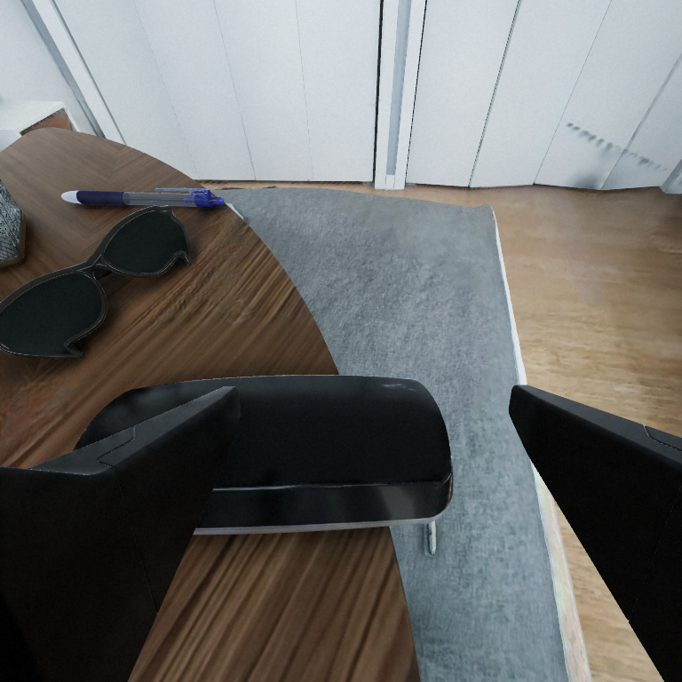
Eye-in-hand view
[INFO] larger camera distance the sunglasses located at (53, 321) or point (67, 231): point (67, 231)
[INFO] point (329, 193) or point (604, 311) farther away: point (604, 311)
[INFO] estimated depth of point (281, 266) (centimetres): 24.4
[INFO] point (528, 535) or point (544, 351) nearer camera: point (528, 535)
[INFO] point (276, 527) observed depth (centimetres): 13.1
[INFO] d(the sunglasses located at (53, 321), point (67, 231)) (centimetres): 12.6
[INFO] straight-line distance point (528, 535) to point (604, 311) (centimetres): 127.2
